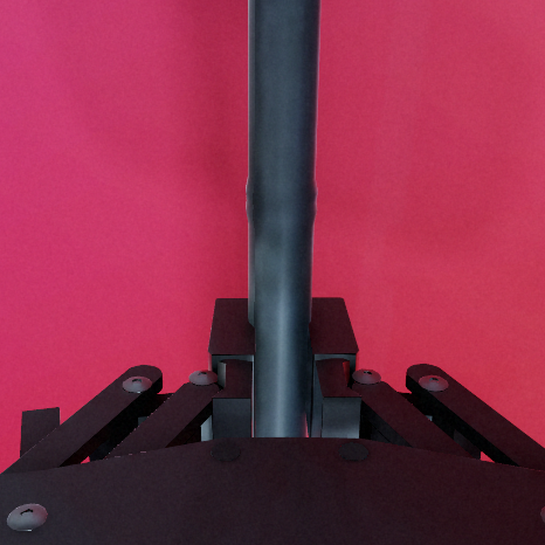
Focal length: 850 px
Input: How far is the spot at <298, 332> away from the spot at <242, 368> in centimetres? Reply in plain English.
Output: Roughly 1.5 cm.
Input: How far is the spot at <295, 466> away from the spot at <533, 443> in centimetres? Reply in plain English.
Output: Roughly 3.5 cm.
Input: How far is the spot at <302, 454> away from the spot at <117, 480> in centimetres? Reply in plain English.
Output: Roughly 2.3 cm.
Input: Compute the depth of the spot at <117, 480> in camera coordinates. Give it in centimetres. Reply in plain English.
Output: It's roughly 10.2 cm from the lens.
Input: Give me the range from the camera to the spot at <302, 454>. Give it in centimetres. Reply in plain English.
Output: Roughly 10.7 cm from the viewpoint.
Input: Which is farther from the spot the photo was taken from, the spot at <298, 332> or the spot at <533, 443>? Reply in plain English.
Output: the spot at <298, 332>
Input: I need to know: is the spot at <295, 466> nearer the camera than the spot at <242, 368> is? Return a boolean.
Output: True
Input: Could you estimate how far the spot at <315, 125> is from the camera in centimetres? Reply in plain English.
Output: That's 13.2 cm.
